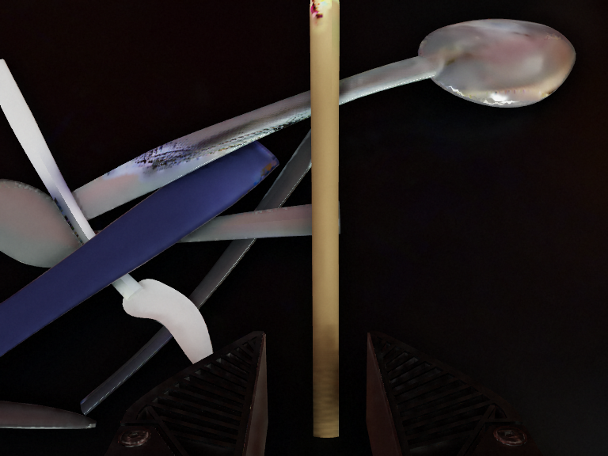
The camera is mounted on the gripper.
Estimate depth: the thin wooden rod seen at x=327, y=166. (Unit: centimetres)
17.3
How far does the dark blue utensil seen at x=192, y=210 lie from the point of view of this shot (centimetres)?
18.1
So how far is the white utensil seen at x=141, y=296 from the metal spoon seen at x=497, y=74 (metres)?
0.132
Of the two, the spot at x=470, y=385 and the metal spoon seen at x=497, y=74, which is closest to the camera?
spot at x=470, y=385
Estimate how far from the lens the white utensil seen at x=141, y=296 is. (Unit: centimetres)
17.9
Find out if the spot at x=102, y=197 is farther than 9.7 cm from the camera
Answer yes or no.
Yes
